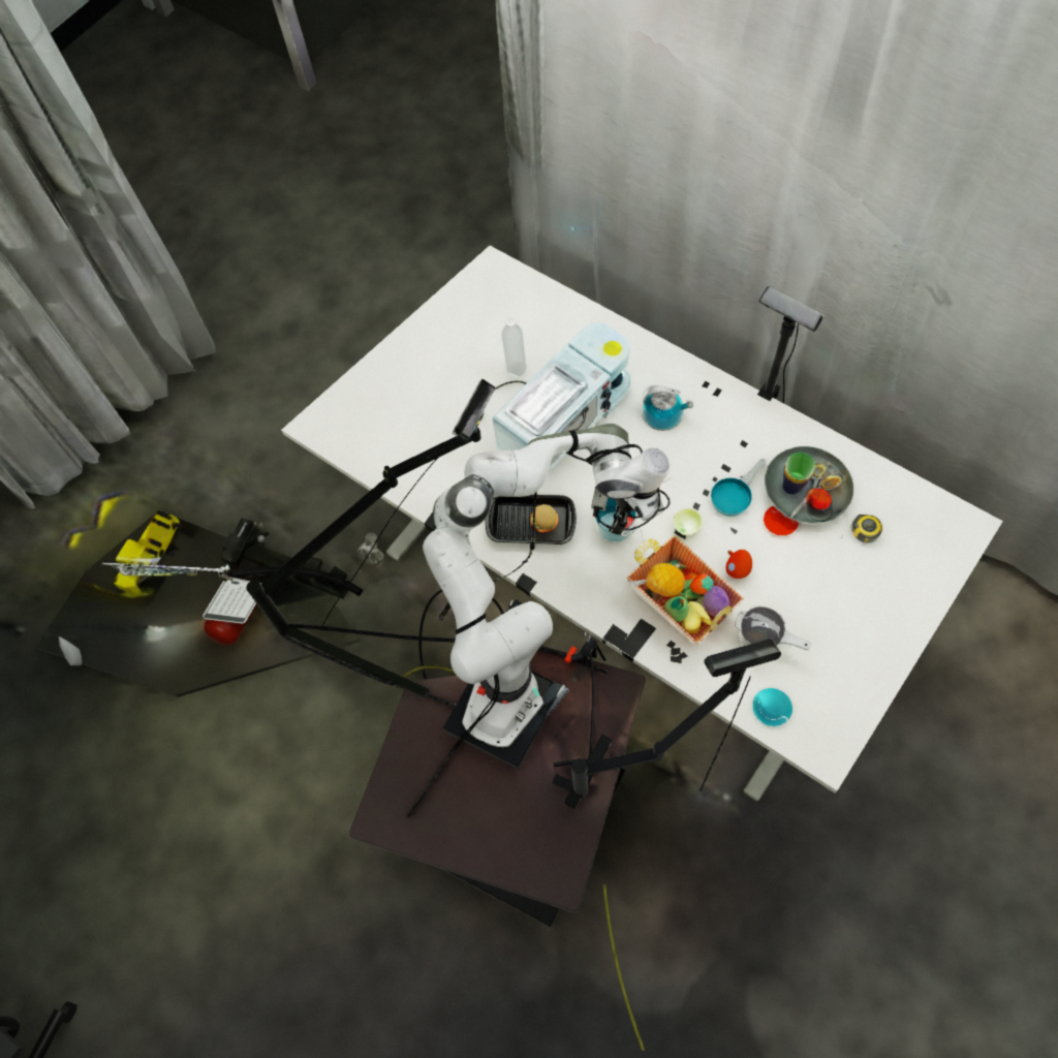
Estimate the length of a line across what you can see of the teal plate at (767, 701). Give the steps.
Physical size ≈ 10.3 cm
Opposite edges: (752, 707), (792, 707)
Apparent size = 792 − 752 = 40 px
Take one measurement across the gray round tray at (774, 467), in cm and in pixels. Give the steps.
Physical size ≈ 24.4 cm
Opposite edges: (764, 485), (853, 485)
Apparent size = 853 − 764 = 89 px
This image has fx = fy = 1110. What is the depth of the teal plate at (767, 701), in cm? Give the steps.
Depth = focal length × physical size ÷ apparent size = 1110 × 10.3 ÷ 40 = 285.8 cm
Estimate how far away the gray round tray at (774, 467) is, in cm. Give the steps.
Depth = focal length × physical size ÷ apparent size = 1110 × 24.4 ÷ 89 = 304.3 cm
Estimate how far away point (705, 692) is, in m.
2.897
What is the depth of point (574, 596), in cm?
303.8
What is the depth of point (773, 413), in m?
3.252
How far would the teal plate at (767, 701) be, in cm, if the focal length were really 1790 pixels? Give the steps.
Depth = focal length × physical size ÷ apparent size = 1790 × 10.3 ÷ 40 = 460.9 cm
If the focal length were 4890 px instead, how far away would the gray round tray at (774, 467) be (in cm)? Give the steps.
Depth = focal length × physical size ÷ apparent size = 4890 × 24.4 ÷ 89 = 1340.6 cm
